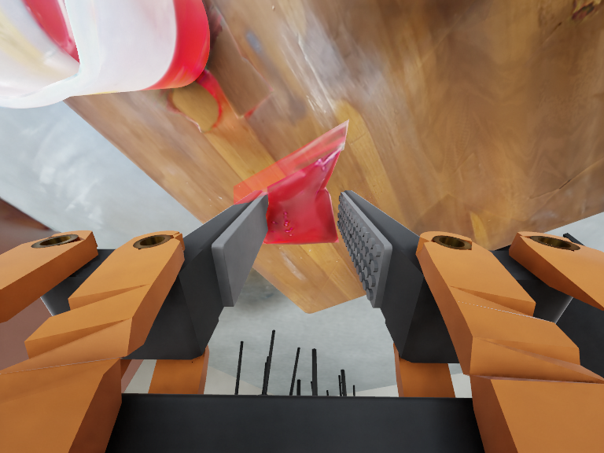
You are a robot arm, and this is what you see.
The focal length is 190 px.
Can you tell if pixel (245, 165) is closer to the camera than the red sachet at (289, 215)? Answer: no
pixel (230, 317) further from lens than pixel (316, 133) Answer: yes
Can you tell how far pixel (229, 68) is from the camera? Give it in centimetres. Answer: 18.3
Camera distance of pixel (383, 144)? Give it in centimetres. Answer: 21.8
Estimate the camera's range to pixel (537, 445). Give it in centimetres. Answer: 1.2
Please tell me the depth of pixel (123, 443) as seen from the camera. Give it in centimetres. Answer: 1.5
